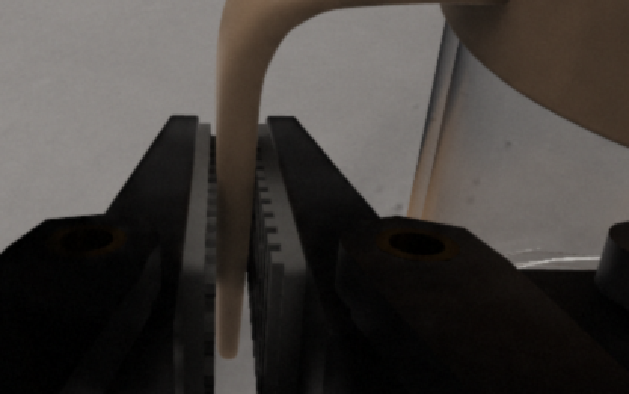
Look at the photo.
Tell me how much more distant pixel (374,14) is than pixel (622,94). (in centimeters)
26 cm
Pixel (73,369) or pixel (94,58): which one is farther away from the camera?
pixel (94,58)
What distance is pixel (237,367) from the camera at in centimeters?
16 cm
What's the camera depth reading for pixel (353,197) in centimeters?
7 cm
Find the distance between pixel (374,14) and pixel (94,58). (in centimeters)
13 cm
